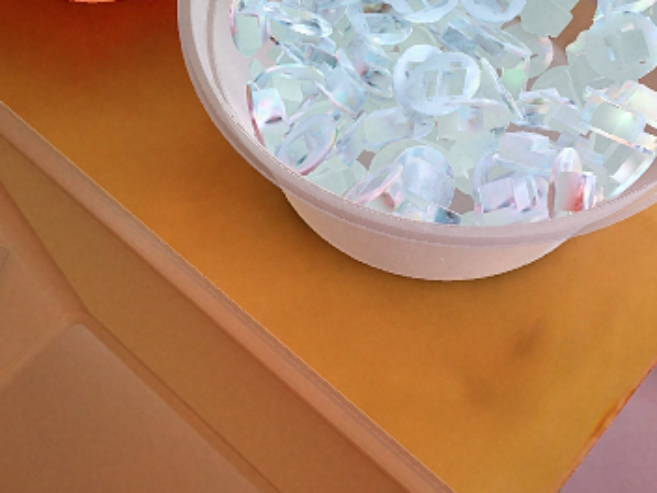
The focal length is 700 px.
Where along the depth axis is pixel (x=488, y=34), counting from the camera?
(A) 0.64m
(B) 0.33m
(B)
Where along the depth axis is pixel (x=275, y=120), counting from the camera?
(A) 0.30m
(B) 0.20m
(A)
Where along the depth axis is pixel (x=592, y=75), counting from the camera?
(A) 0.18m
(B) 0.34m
(B)
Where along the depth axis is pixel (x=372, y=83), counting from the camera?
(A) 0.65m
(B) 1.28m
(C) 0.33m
(C)
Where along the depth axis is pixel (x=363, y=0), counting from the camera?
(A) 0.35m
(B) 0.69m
(A)
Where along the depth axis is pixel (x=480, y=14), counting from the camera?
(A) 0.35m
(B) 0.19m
(A)
